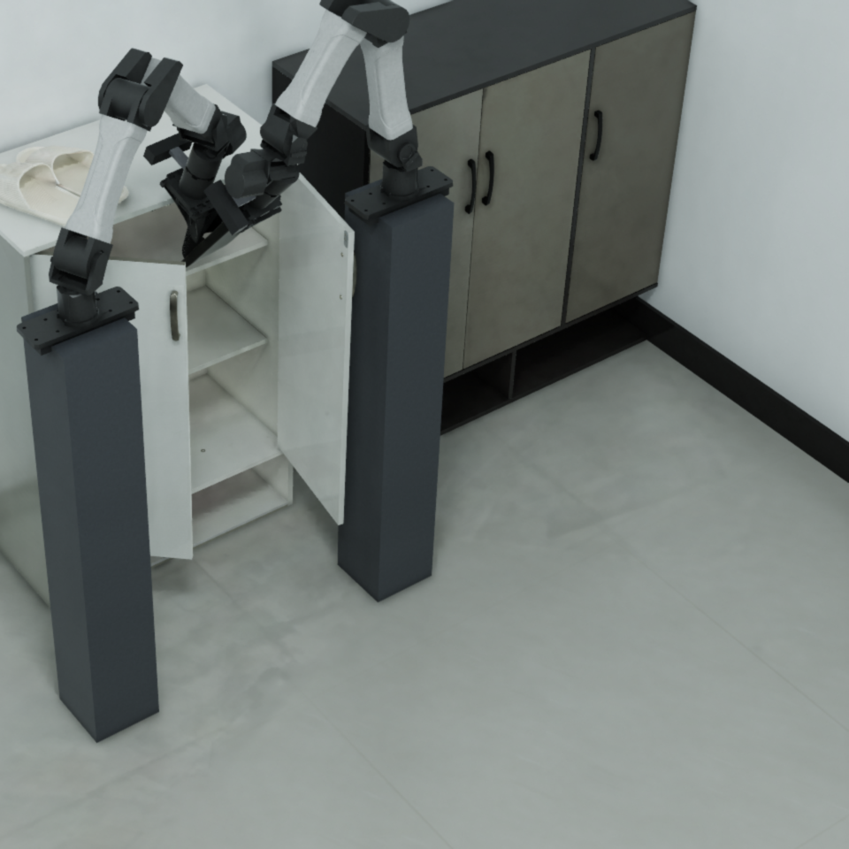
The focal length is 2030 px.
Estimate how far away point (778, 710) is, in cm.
392.1
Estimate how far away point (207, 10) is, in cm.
397.1
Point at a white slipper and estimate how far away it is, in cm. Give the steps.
Location: (18, 184)
Edge pixels: (21, 211), (38, 162)
Size in the image = √((38 - 21)² + (211 - 162)²) = 52 px
Real size ≈ 9.8 cm
Distance from the camera = focal length × real size / size in the image = 2030 × 9.8 / 52 = 382.6 cm
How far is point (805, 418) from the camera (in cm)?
449.2
